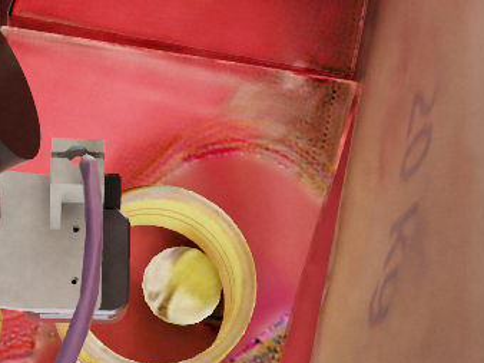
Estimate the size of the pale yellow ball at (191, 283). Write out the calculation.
Real size ≈ 3.6 cm
Edges: (144, 293), (220, 278)
Size in the image = √((220 - 144)² + (293 - 278)²) = 77 px
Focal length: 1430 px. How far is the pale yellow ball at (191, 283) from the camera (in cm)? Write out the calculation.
Distance from the camera = focal length × real size / size in the image = 1430 × 3.6 / 77 = 66.9 cm
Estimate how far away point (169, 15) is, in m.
0.73
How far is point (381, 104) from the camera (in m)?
0.66
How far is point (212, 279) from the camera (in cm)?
66.5
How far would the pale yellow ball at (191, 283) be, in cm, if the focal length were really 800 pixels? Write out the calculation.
Distance from the camera = focal length × real size / size in the image = 800 × 3.6 / 77 = 37.4 cm
